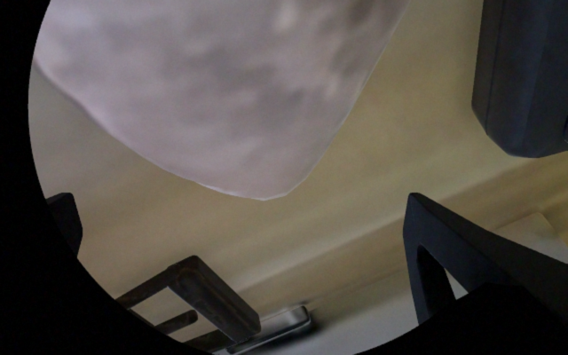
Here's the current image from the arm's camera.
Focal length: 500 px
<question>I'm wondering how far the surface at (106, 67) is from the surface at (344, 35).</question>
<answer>2.0 inches</answer>
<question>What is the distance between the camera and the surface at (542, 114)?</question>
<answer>6.9 inches</answer>
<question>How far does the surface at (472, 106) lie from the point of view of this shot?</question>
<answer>8.2 inches</answer>
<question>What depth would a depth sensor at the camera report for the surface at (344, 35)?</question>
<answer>4.2 inches</answer>
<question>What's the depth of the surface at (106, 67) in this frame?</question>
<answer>4.1 inches</answer>
